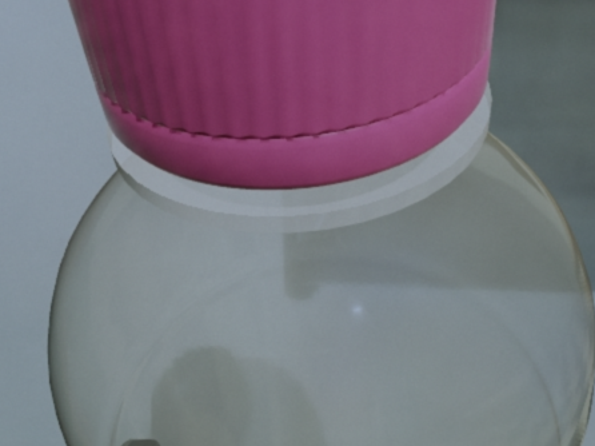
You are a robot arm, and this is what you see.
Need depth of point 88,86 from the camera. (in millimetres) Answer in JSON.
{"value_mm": 179}
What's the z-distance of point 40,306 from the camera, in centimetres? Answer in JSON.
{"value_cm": 20.8}
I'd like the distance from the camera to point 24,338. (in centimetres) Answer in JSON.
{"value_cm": 21.4}
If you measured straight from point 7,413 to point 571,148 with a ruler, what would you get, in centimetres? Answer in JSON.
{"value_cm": 20.2}
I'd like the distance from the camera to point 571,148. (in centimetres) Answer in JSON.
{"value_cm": 17.5}
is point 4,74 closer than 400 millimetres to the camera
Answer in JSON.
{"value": true}
